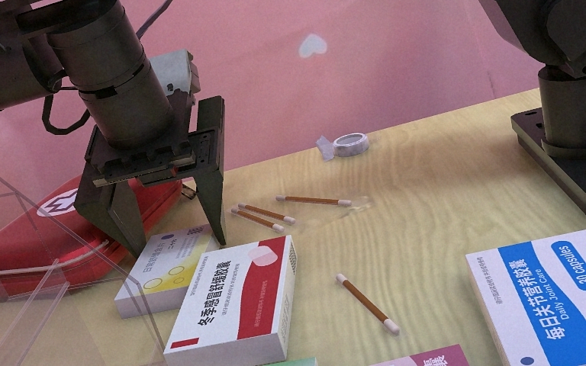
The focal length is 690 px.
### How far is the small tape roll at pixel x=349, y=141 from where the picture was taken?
approx. 710 millimeters

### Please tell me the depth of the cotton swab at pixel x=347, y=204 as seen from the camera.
approx. 577 millimeters

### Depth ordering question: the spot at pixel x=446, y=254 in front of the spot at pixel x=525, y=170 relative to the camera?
yes

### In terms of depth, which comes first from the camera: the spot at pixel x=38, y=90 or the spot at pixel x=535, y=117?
the spot at pixel x=38, y=90

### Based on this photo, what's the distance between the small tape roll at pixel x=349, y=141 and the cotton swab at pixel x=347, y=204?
approx. 147 millimeters

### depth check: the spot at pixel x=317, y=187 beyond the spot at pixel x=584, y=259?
yes

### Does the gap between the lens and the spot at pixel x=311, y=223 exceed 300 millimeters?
yes

